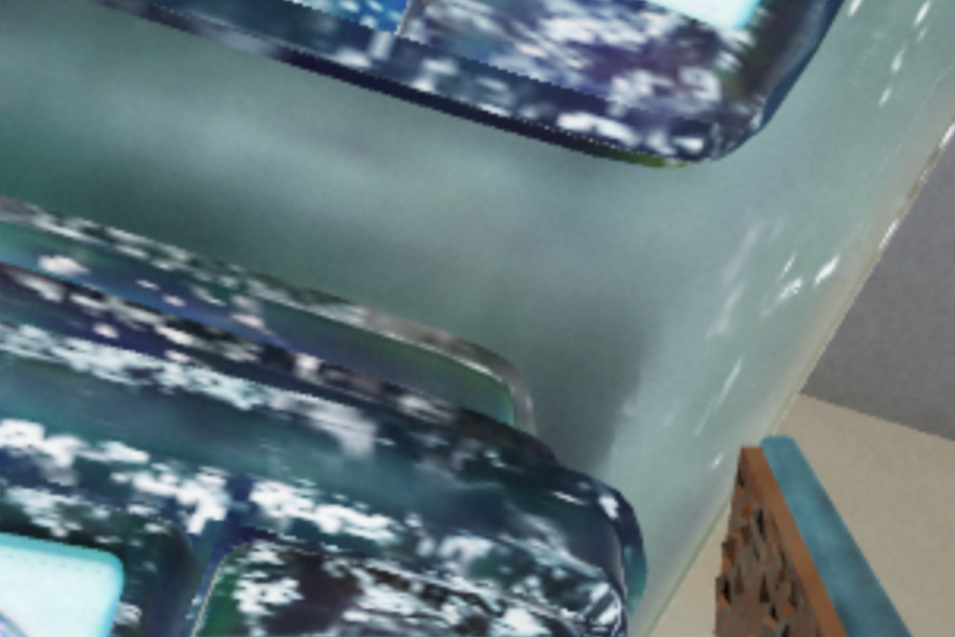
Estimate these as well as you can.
Forward gap along the approach axis between gripper tips and point x=597, y=269? Round it.
Point x=597, y=269 is 6 inches ahead.

Gripper needs to go left or right to reach point x=597, y=269?
My answer: right.

How far does the hand have to reach forward to get level with point x=745, y=130? Round it.
Around 5 inches forward.

how far sideways is point x=745, y=130 from the tool tip
Round it.
Best guess: 3 inches right.

